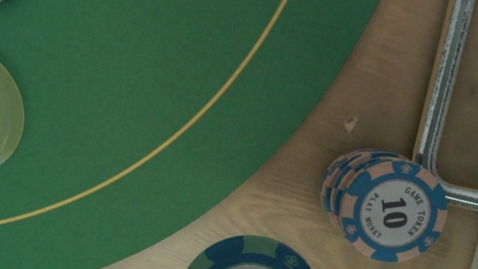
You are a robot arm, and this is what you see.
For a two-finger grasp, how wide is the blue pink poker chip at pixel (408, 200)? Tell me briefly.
Probably around 4.0 cm.

